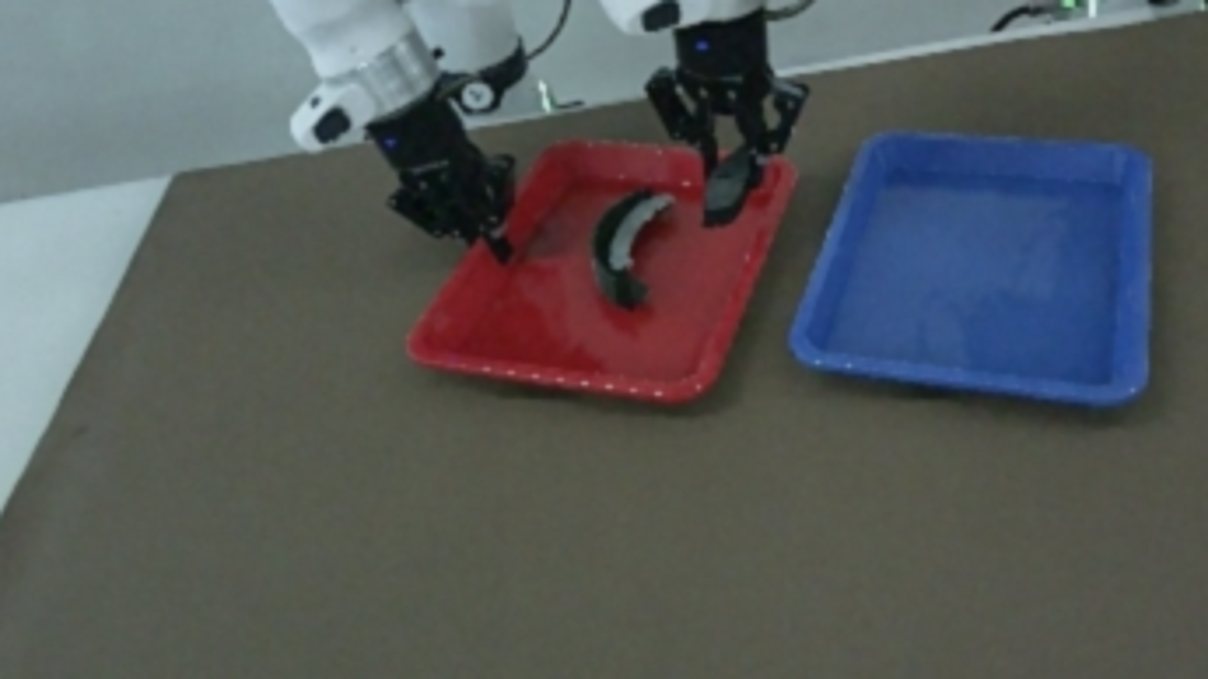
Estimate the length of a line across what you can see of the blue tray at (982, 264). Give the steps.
Physical size ≈ 25.9 cm
Edge pixels: (819, 257), (1148, 277)
Size in pixels = sqrt((1148 - 819)^2 + (277 - 257)^2) = 330 px
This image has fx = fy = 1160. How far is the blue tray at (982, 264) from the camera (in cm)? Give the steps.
Depth = focal length * physical size / size in pixels = 1160 * 25.9 / 330 = 91.0 cm
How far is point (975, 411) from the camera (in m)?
0.860
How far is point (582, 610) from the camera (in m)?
0.752
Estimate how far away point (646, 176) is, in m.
1.156
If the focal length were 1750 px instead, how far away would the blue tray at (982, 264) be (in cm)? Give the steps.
Depth = focal length * physical size / size in pixels = 1750 * 25.9 / 330 = 137.3 cm
